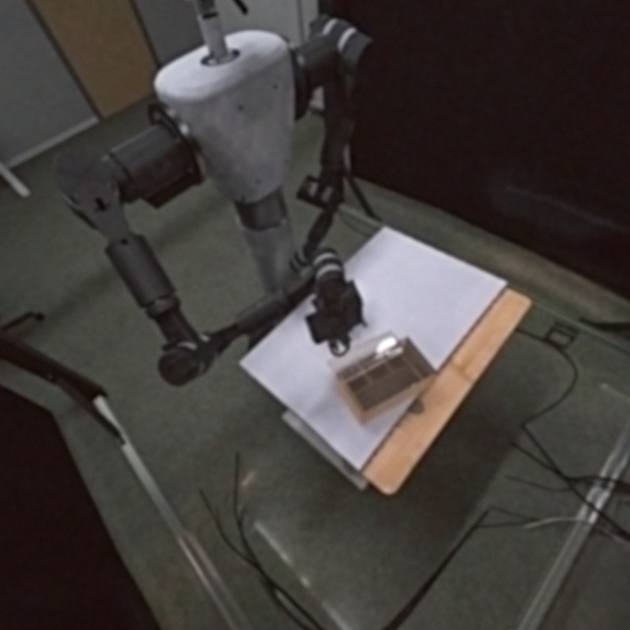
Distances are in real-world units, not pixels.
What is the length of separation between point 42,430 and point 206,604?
40.81 inches

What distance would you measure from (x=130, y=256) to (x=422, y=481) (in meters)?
1.334

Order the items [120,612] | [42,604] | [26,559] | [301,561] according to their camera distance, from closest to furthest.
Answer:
1. [42,604]
2. [26,559]
3. [120,612]
4. [301,561]

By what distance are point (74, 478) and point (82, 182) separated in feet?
4.239

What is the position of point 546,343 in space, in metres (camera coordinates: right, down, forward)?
(1.155, 0.178, 1.591)

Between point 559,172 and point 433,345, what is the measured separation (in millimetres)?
1117

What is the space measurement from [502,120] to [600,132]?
36.1 cm

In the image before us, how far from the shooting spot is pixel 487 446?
131.0 centimetres

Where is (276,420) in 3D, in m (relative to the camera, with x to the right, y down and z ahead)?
(-0.201, 0.550, 1.458)

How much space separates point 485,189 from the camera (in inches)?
69.50

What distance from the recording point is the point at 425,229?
2176mm

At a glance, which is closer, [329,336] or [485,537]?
[329,336]

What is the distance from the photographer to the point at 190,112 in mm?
693

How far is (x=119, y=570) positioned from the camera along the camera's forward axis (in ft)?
3.218

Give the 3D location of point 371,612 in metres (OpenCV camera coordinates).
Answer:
(0.202, 1.104, 0.988)

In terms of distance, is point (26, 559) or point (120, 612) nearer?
point (26, 559)

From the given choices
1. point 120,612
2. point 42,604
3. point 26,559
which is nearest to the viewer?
point 42,604

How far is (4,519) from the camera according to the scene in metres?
0.739

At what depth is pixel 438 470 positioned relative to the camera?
1.265 meters

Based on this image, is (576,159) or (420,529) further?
(576,159)

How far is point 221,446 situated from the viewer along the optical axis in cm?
139.7

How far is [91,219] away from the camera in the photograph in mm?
587

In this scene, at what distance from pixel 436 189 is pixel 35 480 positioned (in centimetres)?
238.7
